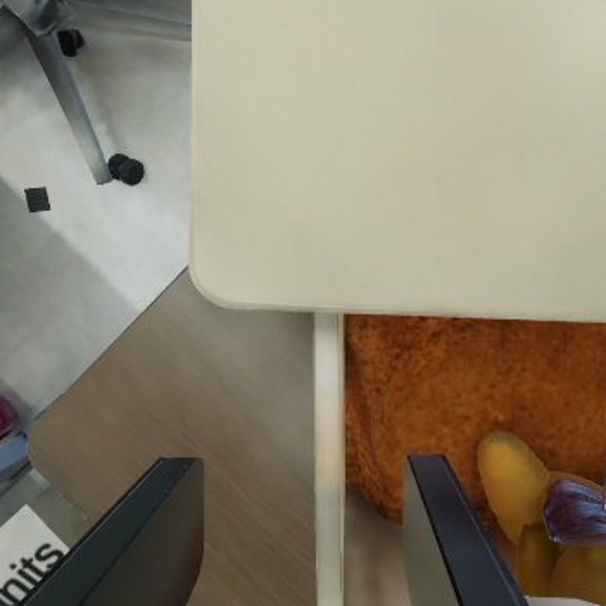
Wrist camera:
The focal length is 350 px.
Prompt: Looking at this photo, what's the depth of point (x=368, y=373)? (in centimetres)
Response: Estimated at 11.8 centimetres.

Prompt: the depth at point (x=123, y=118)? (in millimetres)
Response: About 867 millimetres from the camera.

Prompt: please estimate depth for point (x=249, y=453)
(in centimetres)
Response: The depth is 17.8 centimetres.

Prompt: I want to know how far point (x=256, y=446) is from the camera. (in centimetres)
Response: About 17.7 centimetres from the camera.

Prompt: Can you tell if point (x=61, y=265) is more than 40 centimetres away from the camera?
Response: Yes

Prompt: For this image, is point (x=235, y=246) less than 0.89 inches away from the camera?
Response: No

